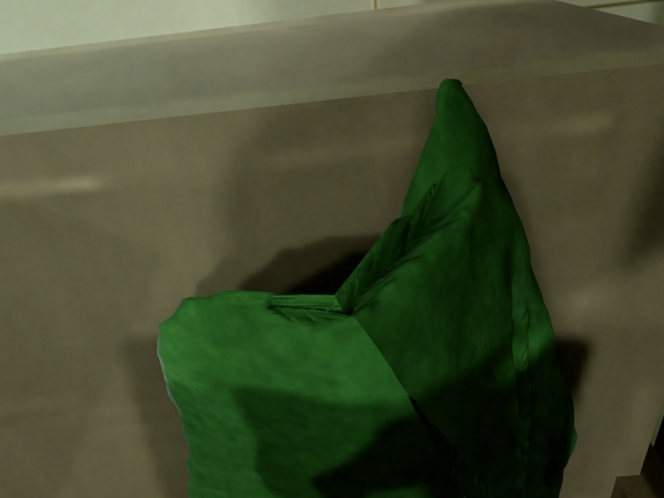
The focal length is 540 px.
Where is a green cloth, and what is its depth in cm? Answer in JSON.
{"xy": [467, 322], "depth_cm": 11.5}
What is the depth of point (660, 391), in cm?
16.6
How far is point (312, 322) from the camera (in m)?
0.091
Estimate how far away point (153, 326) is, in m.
0.151
